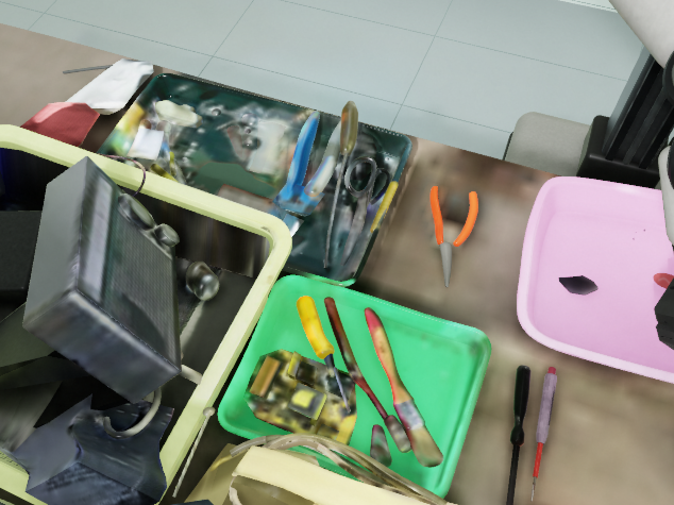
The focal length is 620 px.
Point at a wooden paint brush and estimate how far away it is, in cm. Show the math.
Pixel: (408, 407)
Endpoints: (364, 315), (434, 466)
Apparent size = √((434 - 364)² + (466 - 315)²) = 166 px
Actual size ≈ 16.4 cm
Distance from the camera = focal length · actual size / apparent size = 620 · 16.4 / 166 = 61.3 cm
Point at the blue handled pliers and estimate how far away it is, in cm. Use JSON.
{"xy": [312, 194], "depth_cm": 70.4}
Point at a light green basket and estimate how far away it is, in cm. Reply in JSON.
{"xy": [262, 220], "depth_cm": 61.4}
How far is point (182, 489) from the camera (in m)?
0.58
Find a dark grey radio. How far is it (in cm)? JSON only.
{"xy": [121, 331], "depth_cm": 45.7}
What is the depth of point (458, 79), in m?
1.81
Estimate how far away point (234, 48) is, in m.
1.89
